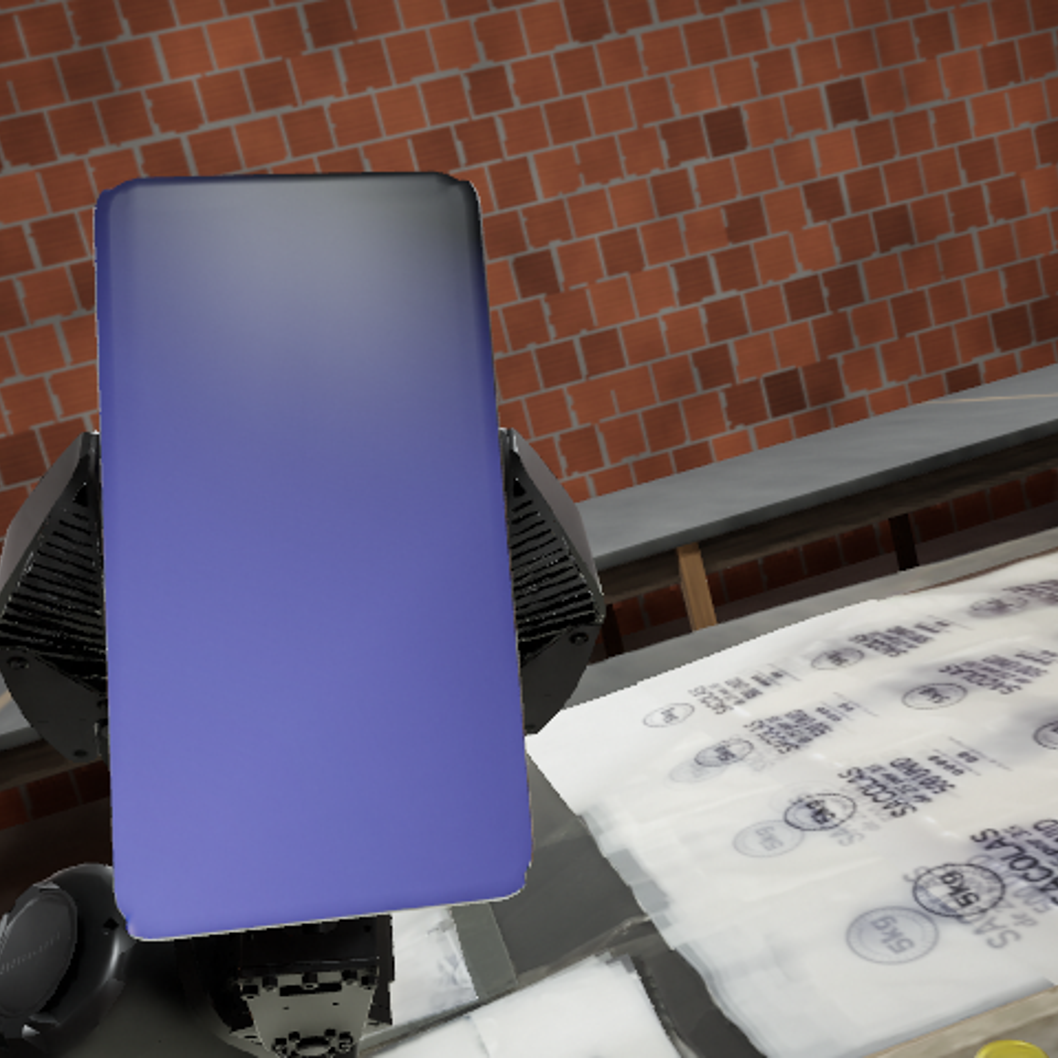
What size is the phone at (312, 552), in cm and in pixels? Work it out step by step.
Real size ≈ 14.8 cm
Edge pixels: (301, 174), (324, 921)
Size in pixels = sqrt((324 - 301)^2 + (921 - 174)^2) = 747 px
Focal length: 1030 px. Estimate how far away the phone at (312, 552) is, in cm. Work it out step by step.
Depth = focal length * real size / size in pixels = 1030 * 14.8 / 747 = 20.4 cm
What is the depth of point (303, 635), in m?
0.192
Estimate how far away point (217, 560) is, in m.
0.194
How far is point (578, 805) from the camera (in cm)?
118.7
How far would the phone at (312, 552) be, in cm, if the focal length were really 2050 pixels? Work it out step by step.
Depth = focal length * real size / size in pixels = 2050 * 14.8 / 747 = 40.6 cm
